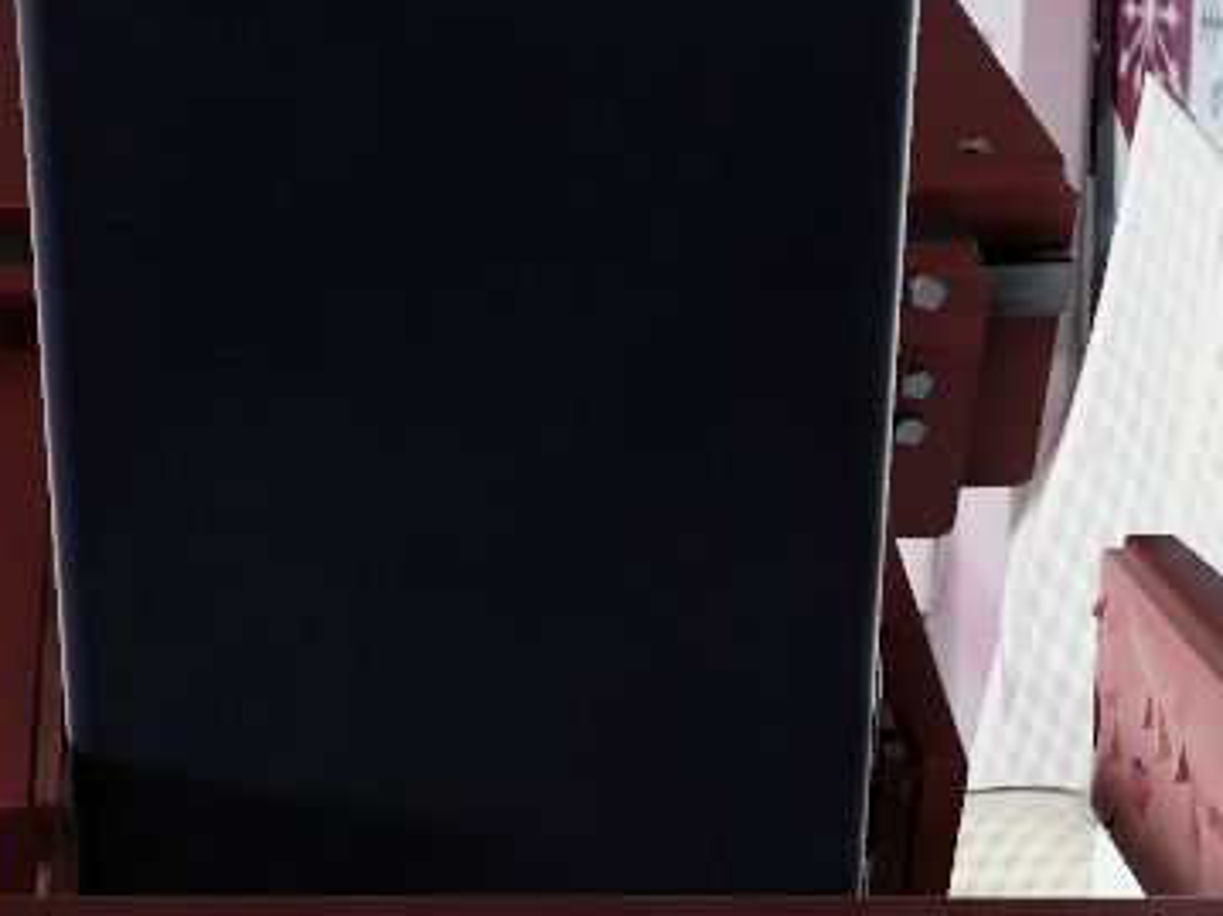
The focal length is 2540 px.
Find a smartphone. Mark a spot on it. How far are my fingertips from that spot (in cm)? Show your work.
Where the fingertips would meet: at (485, 676), depth ≈ 19.4 cm
Smartphone: at (338, 304), depth ≈ 20.8 cm
Forward = object depth − fingertip depth = 20.8 − 19.4 = 1.4 cm
Right of the fingertips ≈ -1.2 cm
Down from the fingertips ≈ -2.8 cm
Total distance = √(forward² + right² + down²) = √(1.4² + (-1.2)² + (-2.8)²) = 3.4 cm
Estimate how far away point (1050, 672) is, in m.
0.861
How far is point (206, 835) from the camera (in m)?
0.227
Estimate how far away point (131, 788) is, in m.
0.225
